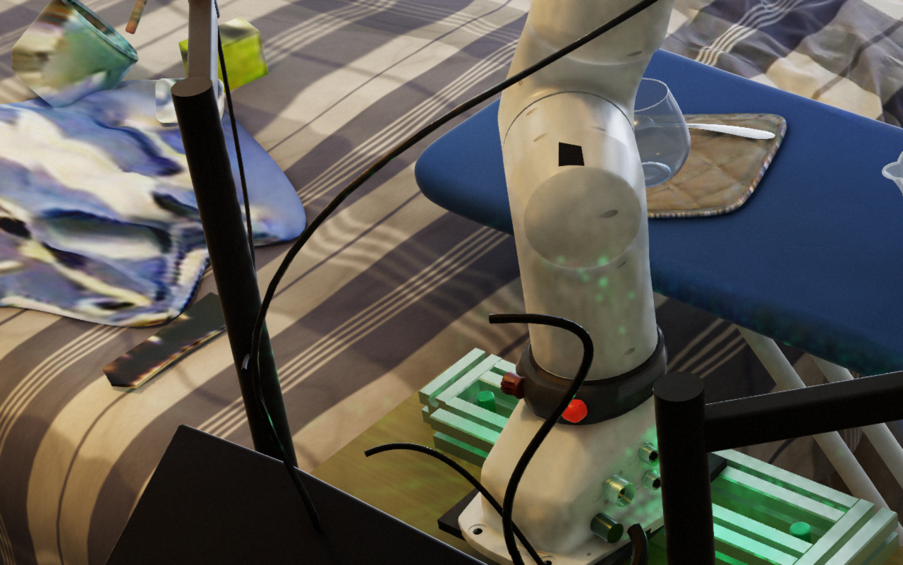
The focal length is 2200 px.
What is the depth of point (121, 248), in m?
2.62
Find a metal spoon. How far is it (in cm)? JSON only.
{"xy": [749, 134], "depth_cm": 231.5}
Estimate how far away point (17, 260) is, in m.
2.64
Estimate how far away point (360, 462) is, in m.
2.12
